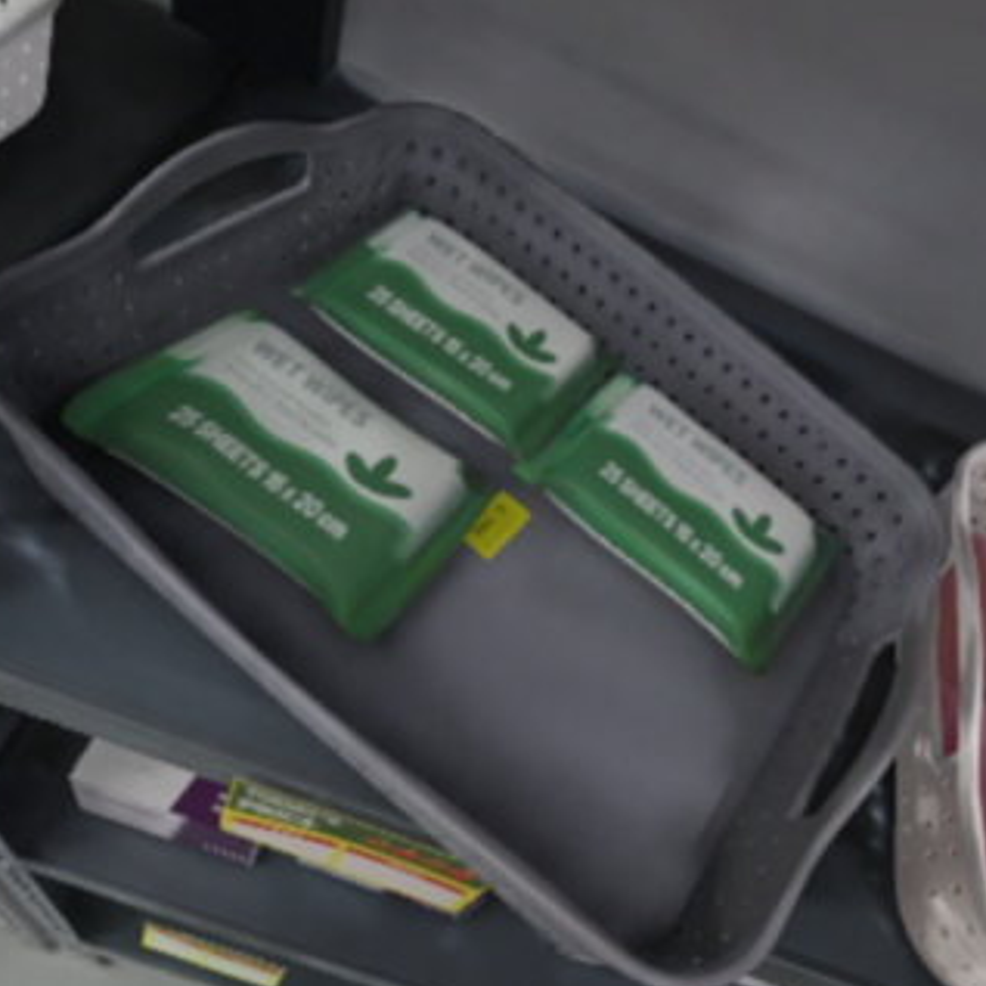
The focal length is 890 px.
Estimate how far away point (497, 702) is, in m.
0.35
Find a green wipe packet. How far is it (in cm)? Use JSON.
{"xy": [305, 500], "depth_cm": 34.4}
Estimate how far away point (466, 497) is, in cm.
38.5
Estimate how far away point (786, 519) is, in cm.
42.9
